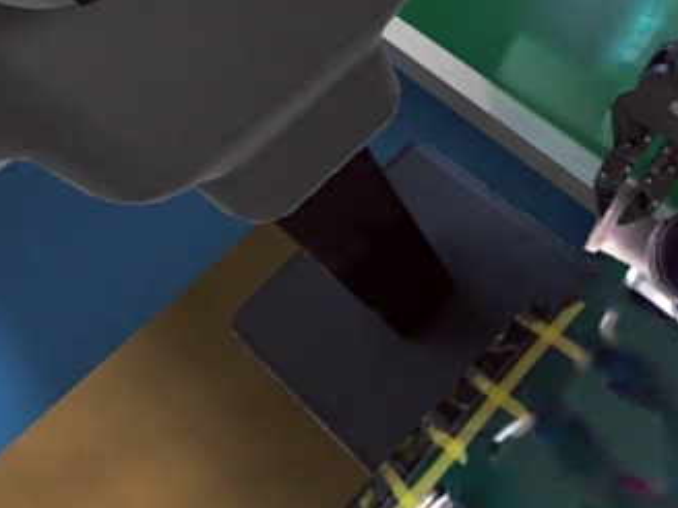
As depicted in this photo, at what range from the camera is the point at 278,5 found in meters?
0.37

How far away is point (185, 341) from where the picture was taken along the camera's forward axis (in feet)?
5.90

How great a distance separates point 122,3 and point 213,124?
3.81 inches

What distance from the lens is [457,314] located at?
50.13 inches

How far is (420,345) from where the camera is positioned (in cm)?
128.1

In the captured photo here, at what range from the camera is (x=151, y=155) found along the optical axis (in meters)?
0.39

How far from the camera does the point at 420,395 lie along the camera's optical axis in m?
1.25

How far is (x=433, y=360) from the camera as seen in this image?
1.26 meters

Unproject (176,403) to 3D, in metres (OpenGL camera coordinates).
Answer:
(-0.313, -0.332, -1.742)

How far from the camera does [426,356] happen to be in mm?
1268

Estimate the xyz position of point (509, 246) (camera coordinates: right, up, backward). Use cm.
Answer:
(36.7, 1.5, -128.2)

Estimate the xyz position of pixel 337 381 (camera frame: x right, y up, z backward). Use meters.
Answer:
(0.033, -0.235, -1.321)

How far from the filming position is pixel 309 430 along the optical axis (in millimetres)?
1589
